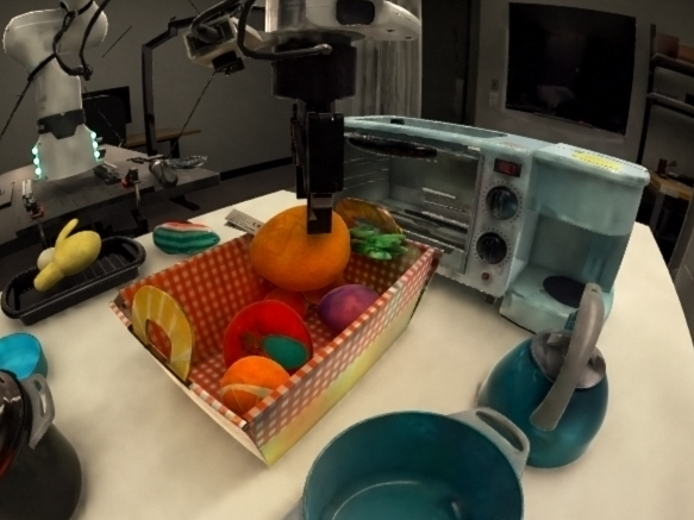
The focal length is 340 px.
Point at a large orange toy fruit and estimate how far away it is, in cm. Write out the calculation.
Location: (279, 244)
Opposite edges: (250, 250), (401, 242)
Apparent size = √((401 - 250)² + (250 - 242)²) = 151 px
Physical size ≈ 14.7 cm
Depth = focal length · physical size / apparent size = 340 · 14.7 / 151 = 33.1 cm
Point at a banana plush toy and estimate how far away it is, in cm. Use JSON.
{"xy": [52, 270], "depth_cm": 37.5}
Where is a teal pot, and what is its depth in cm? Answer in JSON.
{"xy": [370, 497], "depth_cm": 19.9}
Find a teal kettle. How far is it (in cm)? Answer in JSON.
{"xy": [549, 425], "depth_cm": 18.7}
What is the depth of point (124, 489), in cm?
18.1
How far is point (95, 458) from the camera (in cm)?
19.9
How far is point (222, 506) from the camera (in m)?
0.19
